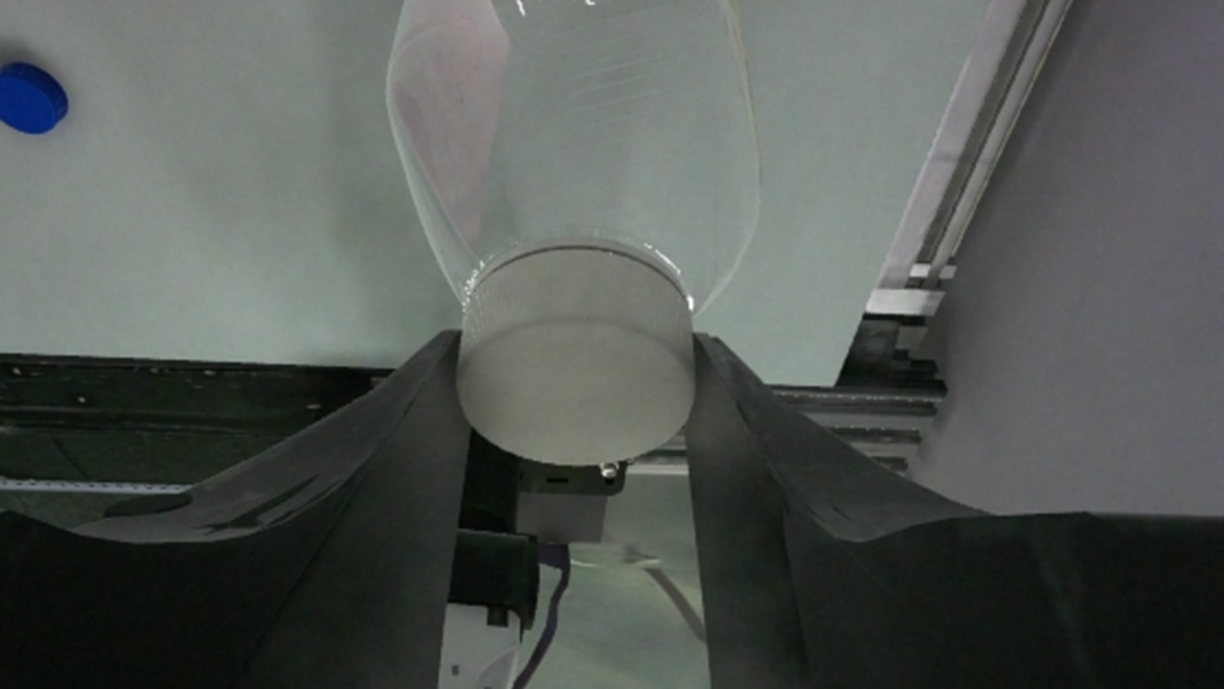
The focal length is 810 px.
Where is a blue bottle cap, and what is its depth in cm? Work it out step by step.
Pixel: (42, 106)
Opposite edges: (2, 121), (49, 74)
Size in pixels = √((49 - 2)² + (121 - 74)²) = 66 px
Physical size ≈ 3.2 cm
Distance from the camera = focal length × physical size / size in pixels = 810 × 3.2 / 66 = 39.3 cm
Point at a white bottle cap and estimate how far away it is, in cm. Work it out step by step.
Pixel: (610, 347)
Opposite edges: (458, 357), (693, 357)
Size in pixels = 693 - 458 = 235 px
Physical size ≈ 3.9 cm
Distance from the camera = focal length × physical size / size in pixels = 810 × 3.9 / 235 = 13.4 cm
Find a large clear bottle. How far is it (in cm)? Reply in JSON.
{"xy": [610, 139], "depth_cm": 14.5}
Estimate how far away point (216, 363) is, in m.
0.504
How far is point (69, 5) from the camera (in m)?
0.352
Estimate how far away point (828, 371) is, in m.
0.517
